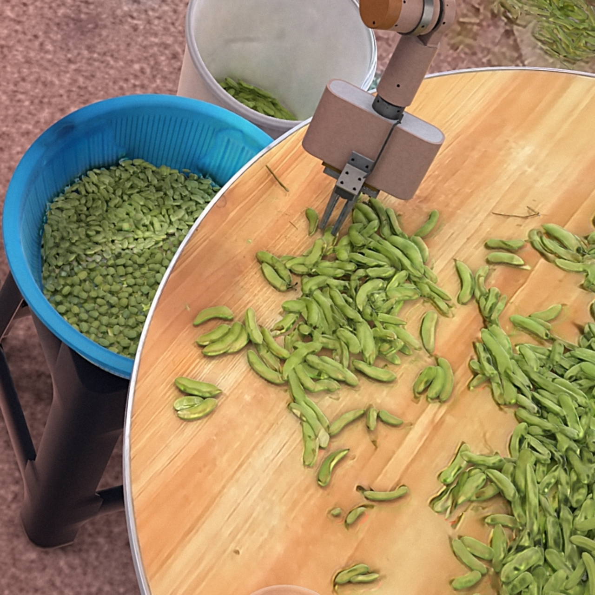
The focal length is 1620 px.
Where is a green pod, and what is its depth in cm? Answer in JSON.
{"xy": [189, 409], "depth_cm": 176.7}
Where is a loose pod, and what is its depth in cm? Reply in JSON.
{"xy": [315, 426], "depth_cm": 179.2}
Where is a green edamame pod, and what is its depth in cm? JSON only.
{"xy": [310, 260], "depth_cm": 189.0}
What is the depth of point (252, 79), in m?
2.91
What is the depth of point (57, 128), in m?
2.13
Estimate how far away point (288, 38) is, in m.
2.81
